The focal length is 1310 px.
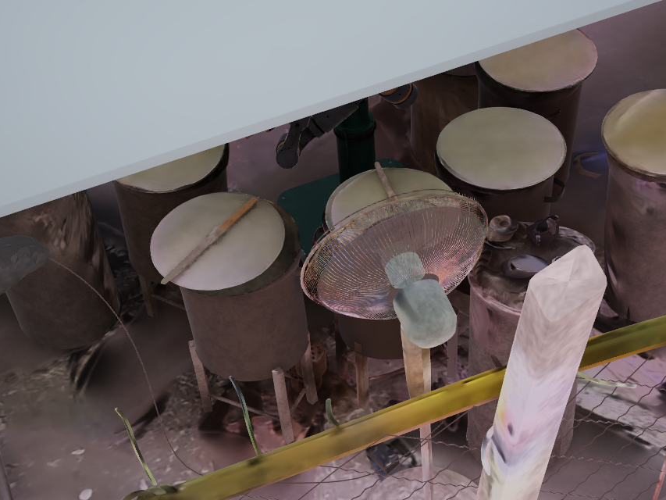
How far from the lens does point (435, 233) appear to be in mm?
3148

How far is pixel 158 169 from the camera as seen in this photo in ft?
13.560

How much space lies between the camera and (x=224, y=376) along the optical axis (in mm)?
4134

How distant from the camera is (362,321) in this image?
13.337ft

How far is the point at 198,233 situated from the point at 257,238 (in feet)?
0.596

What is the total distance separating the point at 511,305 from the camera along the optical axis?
367.0 cm

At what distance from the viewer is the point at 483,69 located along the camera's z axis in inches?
173.08

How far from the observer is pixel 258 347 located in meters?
4.017

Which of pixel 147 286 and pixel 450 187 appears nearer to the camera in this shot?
pixel 450 187

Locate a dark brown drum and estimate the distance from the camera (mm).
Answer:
(256, 348), 4017 mm

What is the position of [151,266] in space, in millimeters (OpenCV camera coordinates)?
(-607, 56, 4405)

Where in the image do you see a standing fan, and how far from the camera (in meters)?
(411, 269), 3.263 meters

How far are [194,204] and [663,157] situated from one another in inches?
56.50

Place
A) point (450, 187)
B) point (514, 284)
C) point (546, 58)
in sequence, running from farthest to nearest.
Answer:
point (546, 58)
point (450, 187)
point (514, 284)

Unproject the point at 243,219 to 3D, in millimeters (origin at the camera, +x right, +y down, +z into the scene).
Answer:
(-267, -90, 3941)

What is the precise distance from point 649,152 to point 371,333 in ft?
3.347

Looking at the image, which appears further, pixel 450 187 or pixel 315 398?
pixel 315 398

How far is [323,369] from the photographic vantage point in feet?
14.507

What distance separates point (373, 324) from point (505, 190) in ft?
1.893
